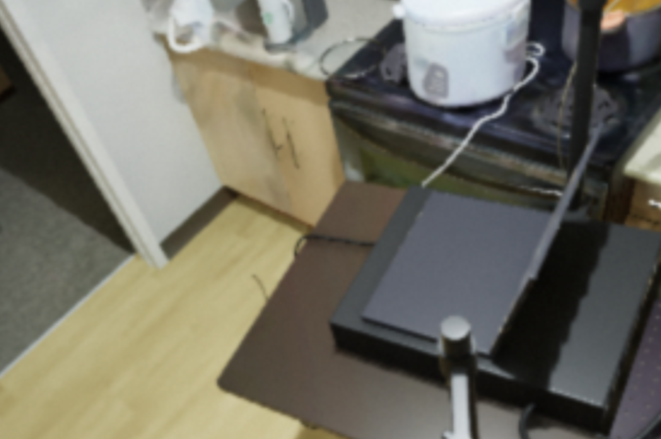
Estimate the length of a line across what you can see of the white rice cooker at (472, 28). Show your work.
Physical size ≈ 25.7 cm
Edge pixels: (403, 28), (528, 28)
Size in the image = 528 − 403 = 125 px
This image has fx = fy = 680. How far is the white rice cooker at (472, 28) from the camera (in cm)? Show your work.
Depth = focal length × physical size ÷ size in the image = 680 × 25.7 ÷ 125 = 139.8 cm
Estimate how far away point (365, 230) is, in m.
1.474
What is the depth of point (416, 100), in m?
1.629
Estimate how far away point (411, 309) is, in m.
1.187
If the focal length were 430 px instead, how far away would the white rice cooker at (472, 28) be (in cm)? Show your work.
Depth = focal length × physical size ÷ size in the image = 430 × 25.7 ÷ 125 = 88.4 cm
